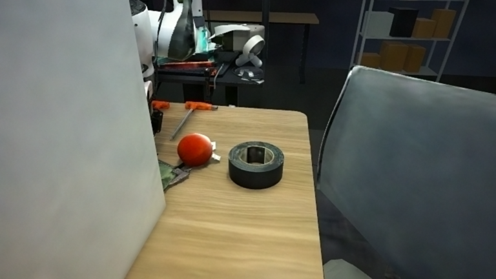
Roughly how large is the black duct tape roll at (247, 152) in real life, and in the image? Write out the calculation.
True span ≈ 12.2 cm
Opposite edges: (228, 165), (283, 165)
Span in pixels = 283 − 228 = 55 px
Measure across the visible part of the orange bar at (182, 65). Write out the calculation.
True span ≈ 22.8 cm
Opposite edges: (159, 66), (218, 64)
Span in pixels = √((218 − 159)² + (66 − 64)²) = 59 px
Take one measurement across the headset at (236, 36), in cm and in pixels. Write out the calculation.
True span ≈ 9.7 cm
Opposite edges: (236, 24), (236, 51)
Span in pixels = 51 − 24 = 27 px
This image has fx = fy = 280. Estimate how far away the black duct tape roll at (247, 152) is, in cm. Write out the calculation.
Depth = focal length × true span ÷ span in pixels = 280 × 12.2 ÷ 55 = 62.1 cm
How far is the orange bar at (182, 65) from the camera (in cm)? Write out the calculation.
Depth = focal length × true span ÷ span in pixels = 280 × 22.8 ÷ 59 = 108.2 cm
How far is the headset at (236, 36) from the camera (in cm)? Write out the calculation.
Depth = focal length × true span ÷ span in pixels = 280 × 9.7 ÷ 27 = 100.6 cm
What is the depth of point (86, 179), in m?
0.321
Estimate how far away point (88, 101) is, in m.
0.312
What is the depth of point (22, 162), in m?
0.239
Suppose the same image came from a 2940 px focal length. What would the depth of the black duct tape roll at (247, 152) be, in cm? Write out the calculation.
Depth = focal length × true span ÷ span in pixels = 2940 × 12.2 ÷ 55 = 652.1 cm
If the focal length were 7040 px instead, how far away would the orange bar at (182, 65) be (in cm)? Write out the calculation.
Depth = focal length × true span ÷ span in pixels = 7040 × 22.8 ÷ 59 = 2720.5 cm
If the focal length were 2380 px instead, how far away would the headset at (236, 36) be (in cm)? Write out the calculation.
Depth = focal length × true span ÷ span in pixels = 2380 × 9.7 ÷ 27 = 855.0 cm
